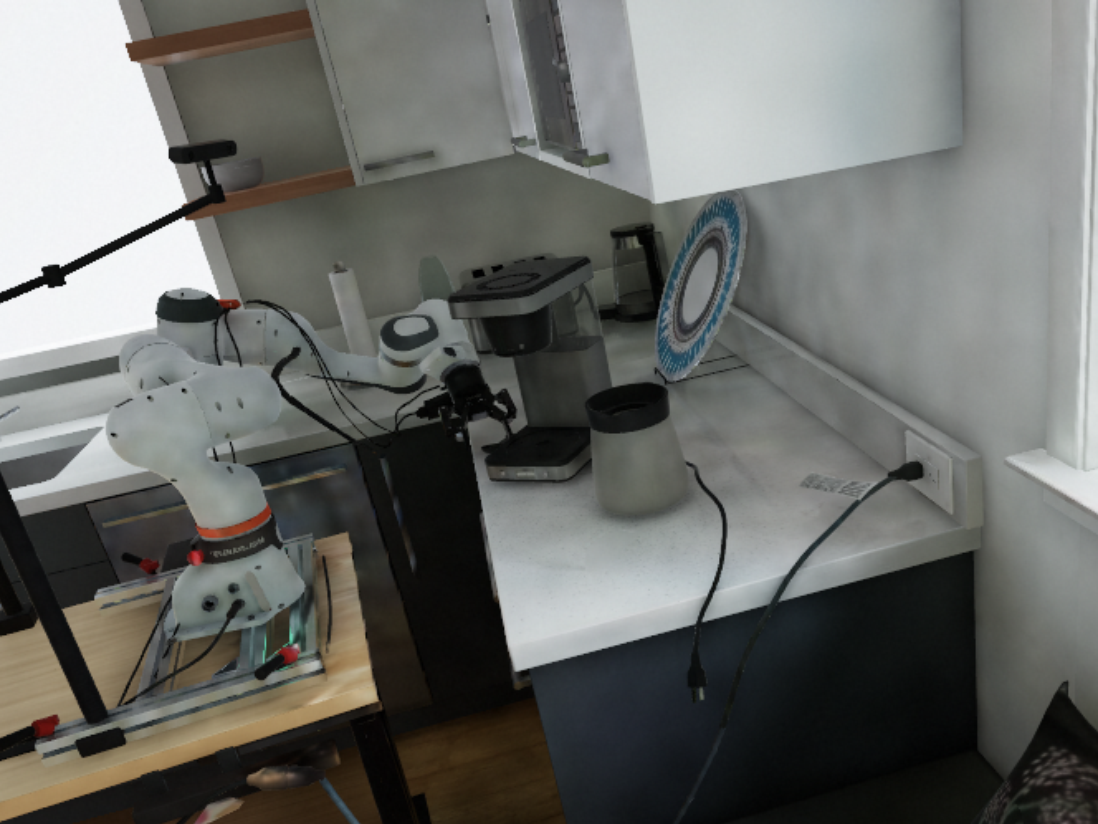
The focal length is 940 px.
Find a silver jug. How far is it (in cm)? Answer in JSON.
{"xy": [634, 422], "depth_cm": 142.0}
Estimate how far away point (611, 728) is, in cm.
129.3
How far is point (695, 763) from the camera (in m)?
1.346
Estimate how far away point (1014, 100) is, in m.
0.994
